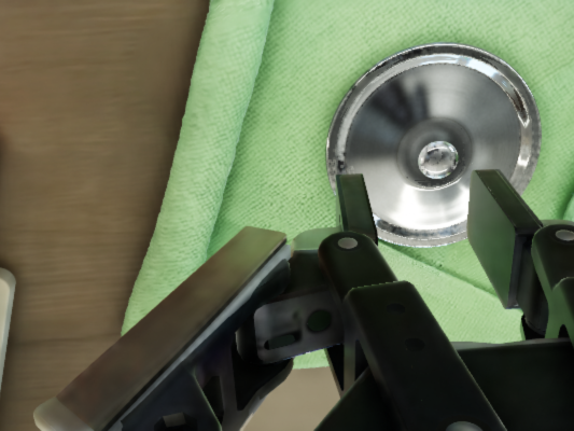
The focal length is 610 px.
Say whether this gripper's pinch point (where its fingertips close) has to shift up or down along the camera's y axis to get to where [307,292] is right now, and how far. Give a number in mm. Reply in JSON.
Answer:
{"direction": "down", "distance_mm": 19}

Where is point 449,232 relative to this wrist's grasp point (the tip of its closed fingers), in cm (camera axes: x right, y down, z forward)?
(4.3, 1.2, 12.3)

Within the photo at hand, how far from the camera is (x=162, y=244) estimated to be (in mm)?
284

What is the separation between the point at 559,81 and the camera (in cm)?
26.5

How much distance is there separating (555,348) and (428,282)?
216 mm

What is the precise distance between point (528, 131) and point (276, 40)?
0.392ft

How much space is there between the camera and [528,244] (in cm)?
13.2

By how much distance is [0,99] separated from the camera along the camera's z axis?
0.272 metres

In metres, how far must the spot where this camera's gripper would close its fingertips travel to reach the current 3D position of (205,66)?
0.113

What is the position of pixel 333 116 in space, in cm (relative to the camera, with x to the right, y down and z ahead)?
(2.0, -4.3, 26.8)

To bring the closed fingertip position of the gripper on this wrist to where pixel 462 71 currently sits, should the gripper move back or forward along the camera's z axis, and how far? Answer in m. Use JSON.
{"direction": "forward", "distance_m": 0.090}

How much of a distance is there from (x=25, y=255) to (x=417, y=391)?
0.271 meters

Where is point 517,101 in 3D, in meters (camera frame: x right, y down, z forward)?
(0.101, -0.050, 0.266)

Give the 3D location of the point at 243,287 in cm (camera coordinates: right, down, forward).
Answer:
(-0.8, 1.3, 10.8)

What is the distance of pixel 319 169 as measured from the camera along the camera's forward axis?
28.5 centimetres

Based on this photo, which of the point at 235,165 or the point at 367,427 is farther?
the point at 235,165

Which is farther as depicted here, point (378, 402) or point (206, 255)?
point (206, 255)

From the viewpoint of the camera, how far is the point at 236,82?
9.53 inches

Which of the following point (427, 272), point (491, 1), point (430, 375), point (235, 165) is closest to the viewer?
point (430, 375)

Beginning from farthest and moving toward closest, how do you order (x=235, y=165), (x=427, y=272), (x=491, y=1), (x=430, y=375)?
(x=427, y=272), (x=235, y=165), (x=491, y=1), (x=430, y=375)

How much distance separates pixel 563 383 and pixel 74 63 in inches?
9.32

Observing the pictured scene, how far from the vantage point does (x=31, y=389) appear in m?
0.348

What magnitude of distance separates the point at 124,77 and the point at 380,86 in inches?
4.37

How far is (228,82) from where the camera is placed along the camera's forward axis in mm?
242

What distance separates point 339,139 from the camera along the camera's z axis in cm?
27.3

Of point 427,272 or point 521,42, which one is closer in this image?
point 521,42

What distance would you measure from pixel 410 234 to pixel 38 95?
18.1 centimetres
